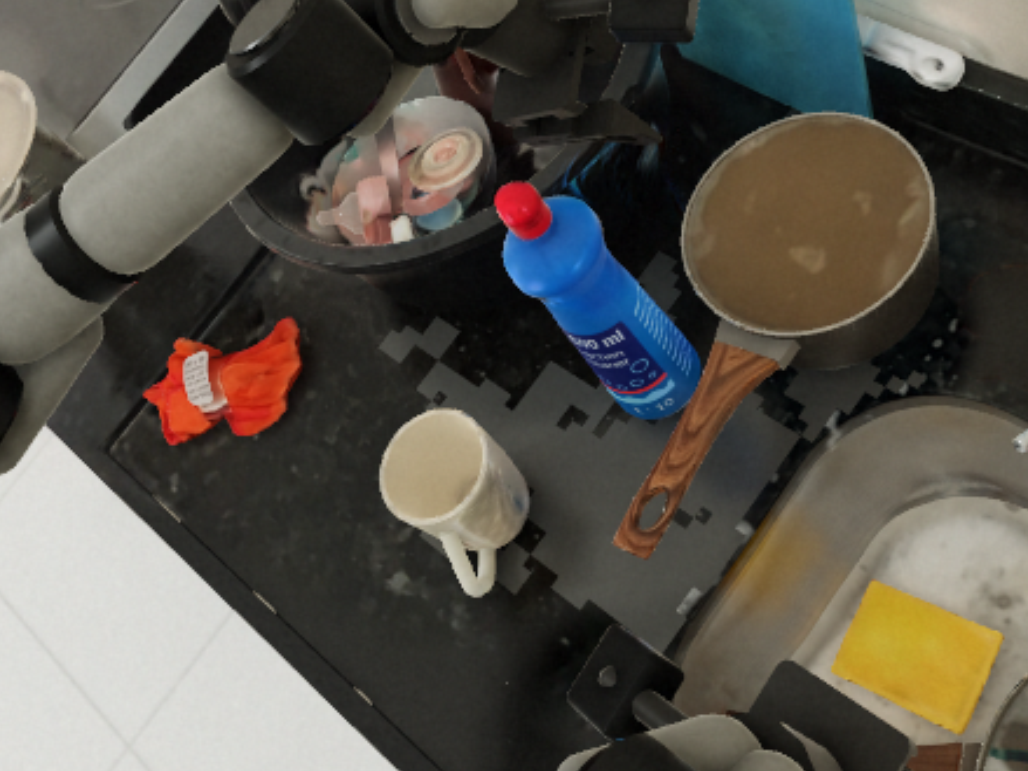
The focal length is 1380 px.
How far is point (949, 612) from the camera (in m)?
1.01
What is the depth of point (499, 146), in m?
1.19
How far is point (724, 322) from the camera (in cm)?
93.8
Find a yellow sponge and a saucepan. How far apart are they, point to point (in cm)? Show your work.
Yellow sponge: at (919, 638), depth ~ 101.6 cm
Saucepan: at (811, 198), depth ~ 94.4 cm
Gap across the image ~ 33.2 cm
Depth gap = 101.6 - 94.4 = 7.2 cm
Total distance = sqrt(gap across the image**2 + depth gap**2) = sqrt(33.2**2 + 7.2**2) = 34.0 cm
